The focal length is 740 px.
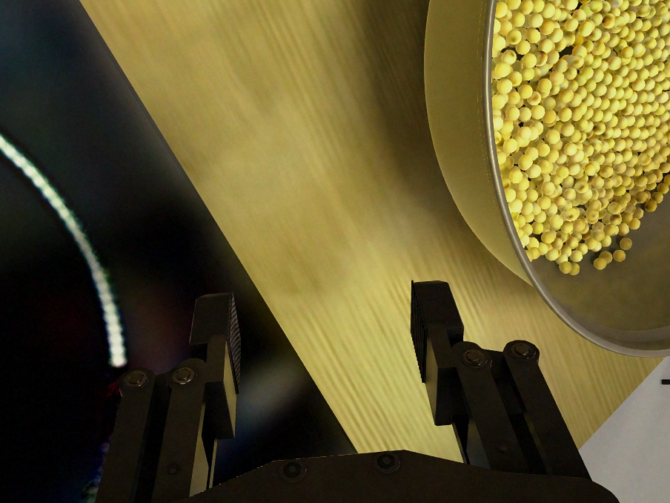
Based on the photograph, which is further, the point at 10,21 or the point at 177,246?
the point at 177,246

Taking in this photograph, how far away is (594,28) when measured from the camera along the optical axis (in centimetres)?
38.5

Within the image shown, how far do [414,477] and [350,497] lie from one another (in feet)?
0.038

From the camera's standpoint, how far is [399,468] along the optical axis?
0.426 ft

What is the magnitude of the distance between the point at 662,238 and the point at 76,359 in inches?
13.26

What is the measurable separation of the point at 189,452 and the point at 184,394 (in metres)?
0.015

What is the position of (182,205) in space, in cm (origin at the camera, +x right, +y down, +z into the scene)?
(-4.9, -1.5, 24.0)

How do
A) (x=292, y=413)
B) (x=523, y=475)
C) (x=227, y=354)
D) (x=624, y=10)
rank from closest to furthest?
(x=523, y=475), (x=227, y=354), (x=292, y=413), (x=624, y=10)

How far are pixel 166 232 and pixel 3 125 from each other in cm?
5.8

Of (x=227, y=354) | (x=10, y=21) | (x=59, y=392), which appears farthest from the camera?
(x=59, y=392)

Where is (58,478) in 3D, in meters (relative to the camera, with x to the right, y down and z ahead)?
(-0.088, 0.072, 0.237)

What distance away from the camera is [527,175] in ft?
1.269

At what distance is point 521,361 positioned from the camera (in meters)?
0.155

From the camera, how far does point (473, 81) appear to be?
27.7cm

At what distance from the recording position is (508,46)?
0.369 m

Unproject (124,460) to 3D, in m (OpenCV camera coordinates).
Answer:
(-0.039, 0.039, 0.137)

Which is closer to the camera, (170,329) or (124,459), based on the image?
(124,459)

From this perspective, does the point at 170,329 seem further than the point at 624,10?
No

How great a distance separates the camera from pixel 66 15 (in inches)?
8.25

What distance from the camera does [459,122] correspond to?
29.4 cm

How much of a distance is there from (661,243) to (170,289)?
303 millimetres

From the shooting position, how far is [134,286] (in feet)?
0.778
